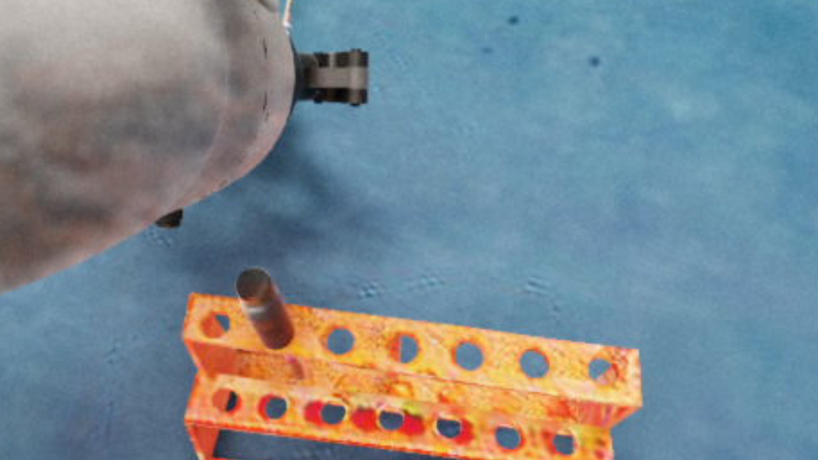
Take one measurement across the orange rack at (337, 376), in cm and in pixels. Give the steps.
Physical size ≈ 17.8 cm
Edge pixels: (195, 378), (610, 434)
Apparent size = sqrt((610 - 195)^2 + (434 - 378)^2) = 419 px
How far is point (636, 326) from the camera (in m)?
0.35
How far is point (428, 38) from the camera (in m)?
0.47
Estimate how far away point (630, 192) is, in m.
0.40
